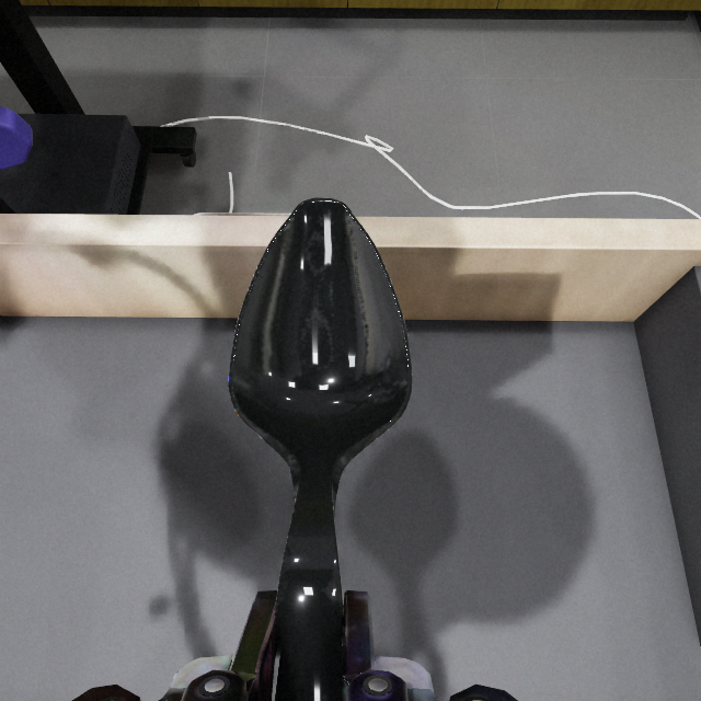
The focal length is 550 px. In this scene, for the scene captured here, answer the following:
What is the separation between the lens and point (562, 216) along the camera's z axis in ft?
4.388

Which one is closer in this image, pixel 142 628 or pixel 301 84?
pixel 142 628

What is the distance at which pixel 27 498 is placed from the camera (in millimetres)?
316

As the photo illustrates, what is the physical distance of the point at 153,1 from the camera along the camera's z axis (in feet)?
4.892

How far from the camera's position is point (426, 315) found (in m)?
0.356

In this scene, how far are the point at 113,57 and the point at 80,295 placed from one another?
1.524 metres

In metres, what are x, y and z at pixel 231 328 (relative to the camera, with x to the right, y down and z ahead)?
(-0.077, -0.015, 0.358)

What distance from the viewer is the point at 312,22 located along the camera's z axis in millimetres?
1597

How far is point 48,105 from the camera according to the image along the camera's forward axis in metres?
1.173

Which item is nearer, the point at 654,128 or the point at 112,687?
the point at 112,687

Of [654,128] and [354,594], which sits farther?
[654,128]

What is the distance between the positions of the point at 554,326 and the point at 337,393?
8.76 inches

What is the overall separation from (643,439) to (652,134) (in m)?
1.404

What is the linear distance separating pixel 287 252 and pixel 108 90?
1610mm

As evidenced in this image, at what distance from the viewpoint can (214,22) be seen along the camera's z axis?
1597mm

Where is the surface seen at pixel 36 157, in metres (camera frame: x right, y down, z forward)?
(-0.648, -0.399, 1.143)

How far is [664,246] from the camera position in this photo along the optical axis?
0.283 metres
